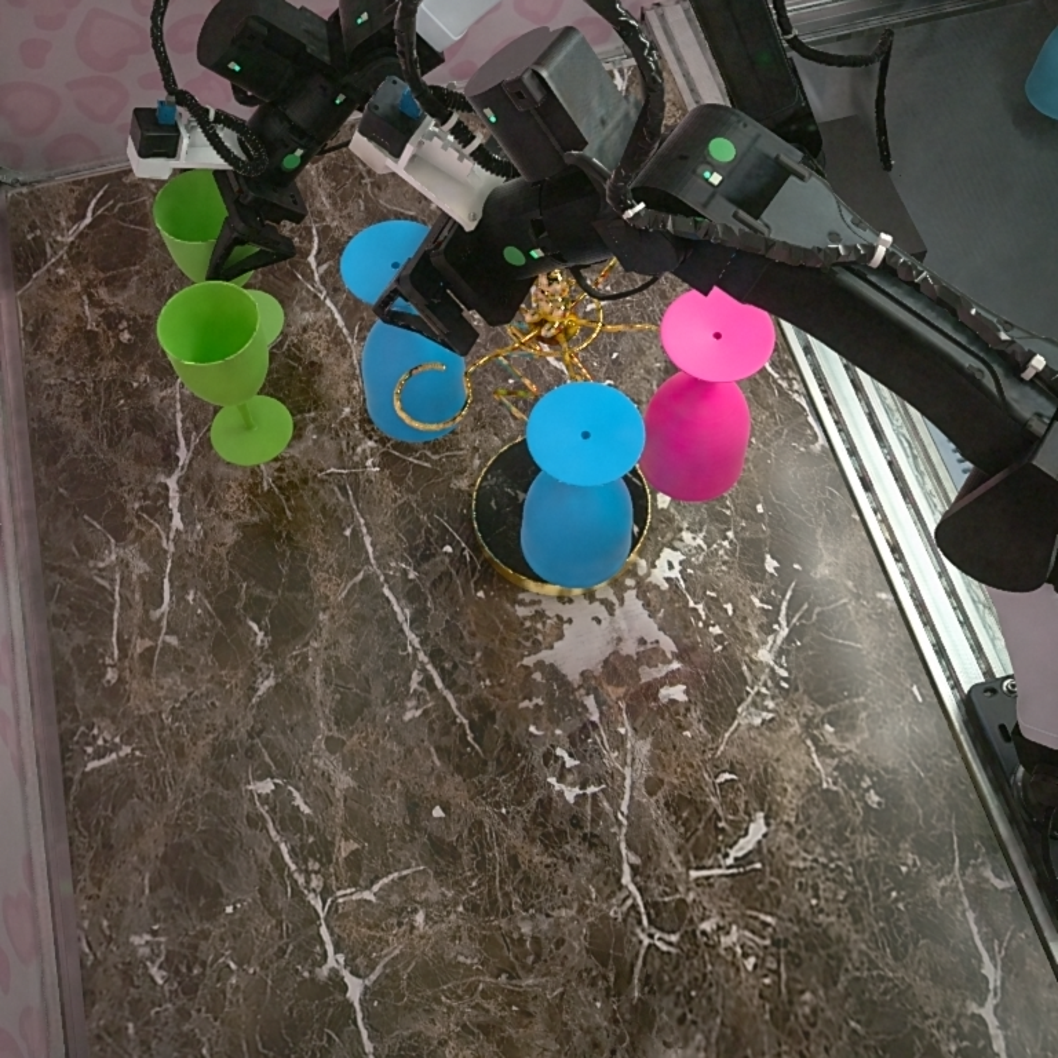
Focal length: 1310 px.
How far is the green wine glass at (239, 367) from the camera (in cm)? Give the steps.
True size ≈ 6.9 cm
Edges: (192, 391), (268, 353)
Apparent size = √((268 - 192)² + (391 - 353)²) = 85 px
Depth = focal length × true size / apparent size = 1310 × 6.9 / 85 = 106.3 cm
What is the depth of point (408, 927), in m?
0.995
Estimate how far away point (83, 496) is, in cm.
117.2
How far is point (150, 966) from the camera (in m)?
0.987
